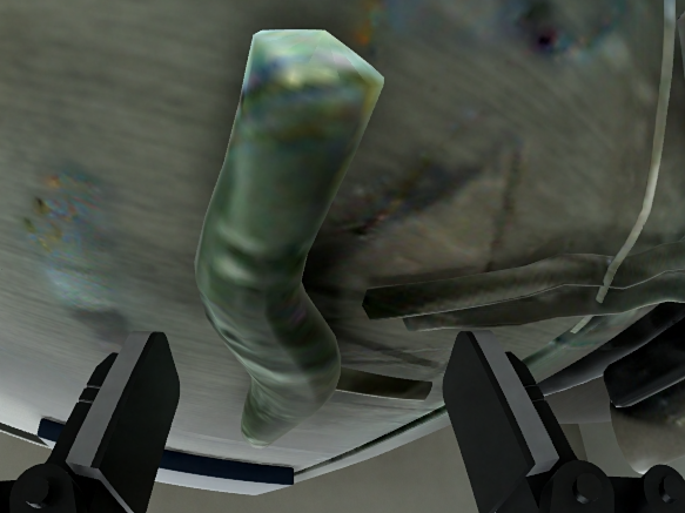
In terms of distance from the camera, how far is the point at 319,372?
0.233 feet

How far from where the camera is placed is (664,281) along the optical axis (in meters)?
0.072

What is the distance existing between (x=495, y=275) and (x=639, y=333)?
155 millimetres

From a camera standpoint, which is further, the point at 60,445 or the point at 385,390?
the point at 385,390

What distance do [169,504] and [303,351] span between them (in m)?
1.121

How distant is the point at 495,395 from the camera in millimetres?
62

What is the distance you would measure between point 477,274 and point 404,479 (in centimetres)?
143.3

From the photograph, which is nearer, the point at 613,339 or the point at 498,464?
the point at 498,464

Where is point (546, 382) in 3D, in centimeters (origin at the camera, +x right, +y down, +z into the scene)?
(13.7, 8.0, 21.5)

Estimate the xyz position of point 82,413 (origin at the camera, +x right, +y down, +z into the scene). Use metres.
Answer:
(-0.048, 0.029, 0.054)

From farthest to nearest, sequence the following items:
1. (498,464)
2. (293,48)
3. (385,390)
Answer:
(385,390)
(498,464)
(293,48)

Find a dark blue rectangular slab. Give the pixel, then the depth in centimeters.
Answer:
(212, 470), 20.9 centimeters

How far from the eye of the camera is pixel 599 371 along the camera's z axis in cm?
20.5

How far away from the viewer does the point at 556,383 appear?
215mm

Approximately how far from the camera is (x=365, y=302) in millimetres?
78

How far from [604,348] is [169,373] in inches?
8.30

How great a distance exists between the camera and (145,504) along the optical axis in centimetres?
5.5

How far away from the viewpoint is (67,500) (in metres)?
0.035
